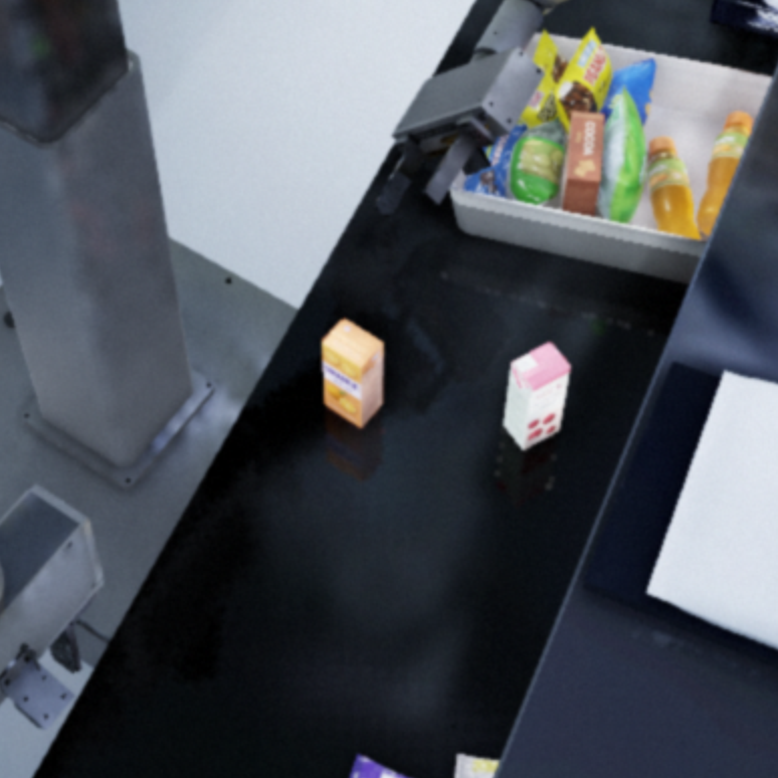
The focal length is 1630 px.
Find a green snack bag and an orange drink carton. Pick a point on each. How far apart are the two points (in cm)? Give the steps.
Green snack bag: pixel (624, 204), depth ~ 172.4 cm
Orange drink carton: pixel (346, 342), depth ~ 162.1 cm
Gap across the image ~ 32.9 cm
Depth gap = 172.4 - 162.1 = 10.3 cm
Distance = sqrt(gap across the image**2 + depth gap**2) = sqrt(32.9**2 + 10.3**2) = 34.5 cm
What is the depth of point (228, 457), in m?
1.683
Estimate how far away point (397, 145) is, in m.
1.739
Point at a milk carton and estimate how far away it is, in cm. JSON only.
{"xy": [529, 393], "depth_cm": 158.6}
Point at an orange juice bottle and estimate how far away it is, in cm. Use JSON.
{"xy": [674, 189], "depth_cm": 180.1}
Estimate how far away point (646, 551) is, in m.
1.140
